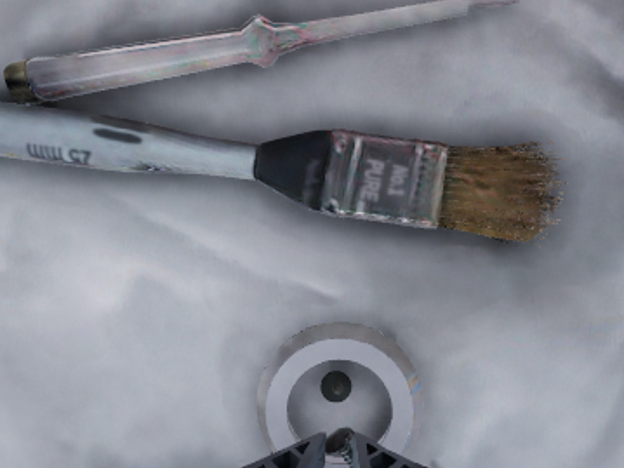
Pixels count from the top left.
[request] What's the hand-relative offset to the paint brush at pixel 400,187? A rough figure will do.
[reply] 2 centimetres right, then 6 centimetres up, then 3 centimetres forward
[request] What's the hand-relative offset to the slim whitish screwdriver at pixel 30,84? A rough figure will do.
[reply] 8 centimetres left, then 9 centimetres up, then 3 centimetres forward
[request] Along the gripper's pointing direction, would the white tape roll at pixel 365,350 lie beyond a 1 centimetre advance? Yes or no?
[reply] Yes
